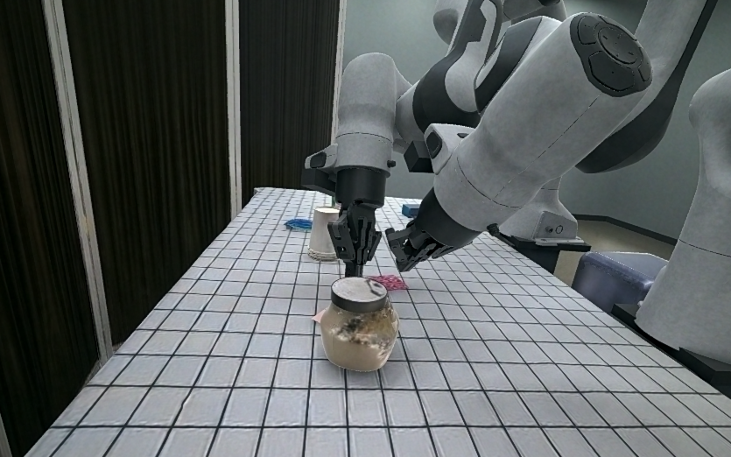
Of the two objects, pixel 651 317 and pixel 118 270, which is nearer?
pixel 651 317

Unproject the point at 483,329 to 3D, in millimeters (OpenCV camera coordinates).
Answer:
(169, 145, 494)

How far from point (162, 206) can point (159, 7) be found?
0.61m

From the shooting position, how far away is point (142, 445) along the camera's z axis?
27.8cm

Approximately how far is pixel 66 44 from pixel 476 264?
115.6 centimetres

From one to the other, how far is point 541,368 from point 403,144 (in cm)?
36.6

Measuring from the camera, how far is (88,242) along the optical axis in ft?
3.43

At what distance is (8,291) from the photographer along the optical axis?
2.286ft

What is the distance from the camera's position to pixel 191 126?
123.7 cm

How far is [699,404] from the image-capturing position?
1.265 ft

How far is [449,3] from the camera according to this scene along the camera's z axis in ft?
1.85

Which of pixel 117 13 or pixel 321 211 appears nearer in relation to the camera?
pixel 321 211

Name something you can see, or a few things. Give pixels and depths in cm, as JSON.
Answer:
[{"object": "brown jar", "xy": [371, 335], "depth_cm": 36.3}]

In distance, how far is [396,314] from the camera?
0.41 m

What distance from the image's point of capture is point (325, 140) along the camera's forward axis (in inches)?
66.95

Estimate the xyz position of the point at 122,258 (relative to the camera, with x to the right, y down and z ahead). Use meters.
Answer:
(-0.796, 0.100, 1.146)

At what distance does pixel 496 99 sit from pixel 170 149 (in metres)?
1.20

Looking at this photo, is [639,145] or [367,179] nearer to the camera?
[639,145]
